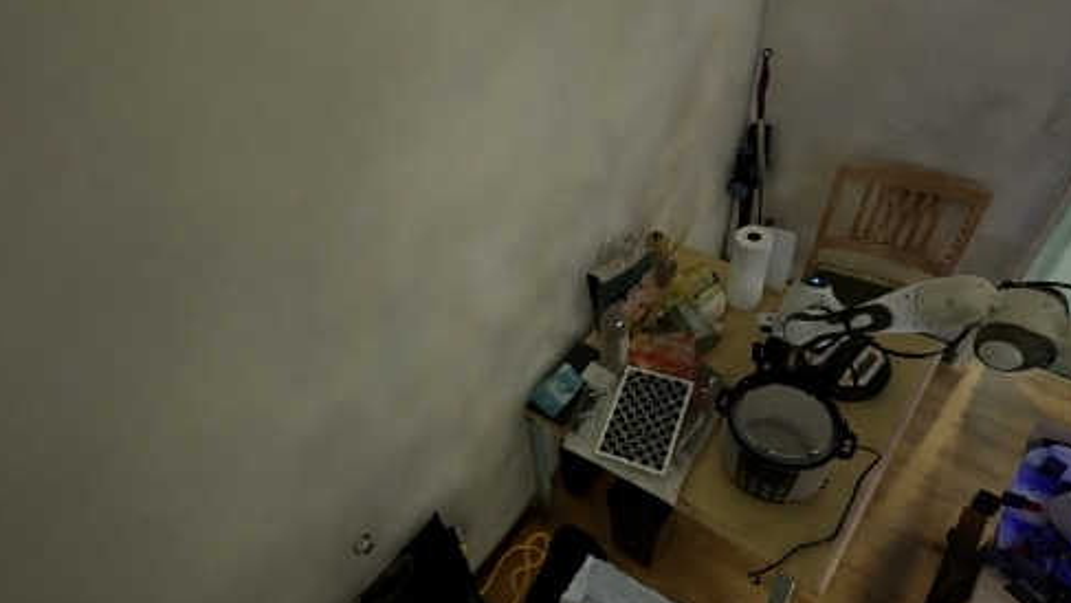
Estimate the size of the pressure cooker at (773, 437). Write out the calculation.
True size ≈ 31.5 cm
Endpoints: (723, 468), (833, 402)
Size in pixels = √((833 − 723)² + (468 − 402)²) = 128 px
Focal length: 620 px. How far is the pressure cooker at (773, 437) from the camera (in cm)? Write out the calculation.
Distance from the camera = focal length × true size ÷ size in pixels = 620 × 31.5 ÷ 128 = 152.6 cm
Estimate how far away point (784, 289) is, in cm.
208.2
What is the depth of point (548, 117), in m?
1.46
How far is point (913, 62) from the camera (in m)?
2.01
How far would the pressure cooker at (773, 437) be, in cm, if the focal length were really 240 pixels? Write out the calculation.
Distance from the camera = focal length × true size ÷ size in pixels = 240 × 31.5 ÷ 128 = 59.1 cm
